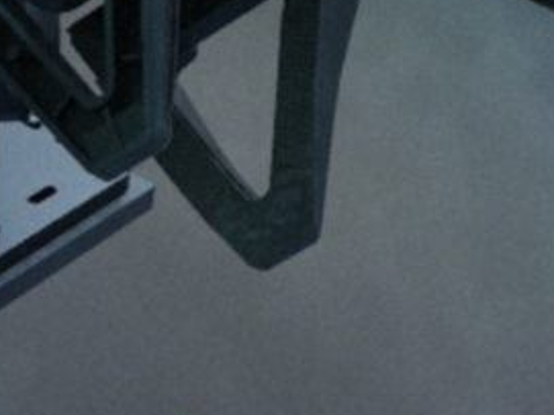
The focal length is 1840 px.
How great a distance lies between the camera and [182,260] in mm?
1242

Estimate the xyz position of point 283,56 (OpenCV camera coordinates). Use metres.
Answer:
(0.001, -0.029, 0.346)

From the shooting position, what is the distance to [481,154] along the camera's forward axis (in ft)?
3.406

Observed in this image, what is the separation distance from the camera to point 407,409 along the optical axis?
1.173 m

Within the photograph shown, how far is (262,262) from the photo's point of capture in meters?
0.334

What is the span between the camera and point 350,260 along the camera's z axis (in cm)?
114.2

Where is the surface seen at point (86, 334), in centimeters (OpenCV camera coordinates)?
(-13.9, 9.3, 134.7)

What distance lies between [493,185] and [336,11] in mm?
702

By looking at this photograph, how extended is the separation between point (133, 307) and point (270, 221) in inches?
38.24

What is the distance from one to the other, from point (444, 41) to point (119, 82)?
28.85 inches

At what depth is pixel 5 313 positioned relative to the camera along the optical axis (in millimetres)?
1400

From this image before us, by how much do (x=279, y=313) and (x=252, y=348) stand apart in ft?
0.148

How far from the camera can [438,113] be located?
1.043 m

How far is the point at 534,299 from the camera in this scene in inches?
41.90

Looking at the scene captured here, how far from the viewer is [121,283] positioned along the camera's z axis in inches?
50.95

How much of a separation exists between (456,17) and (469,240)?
14.2 centimetres

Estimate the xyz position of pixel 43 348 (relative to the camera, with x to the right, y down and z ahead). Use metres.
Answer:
(-0.176, 0.107, 1.390)
